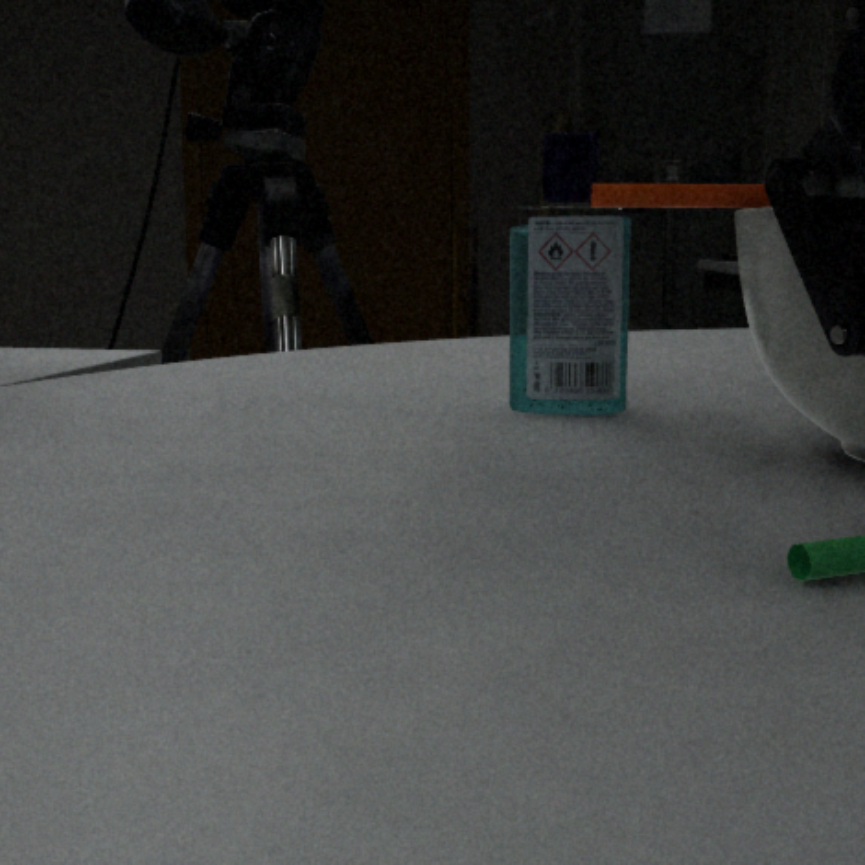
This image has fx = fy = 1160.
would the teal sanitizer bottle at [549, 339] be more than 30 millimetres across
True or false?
true
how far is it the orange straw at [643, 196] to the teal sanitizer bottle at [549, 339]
about 96 millimetres
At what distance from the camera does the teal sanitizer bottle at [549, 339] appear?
about 477 millimetres
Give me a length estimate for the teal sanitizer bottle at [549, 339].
about 87 millimetres
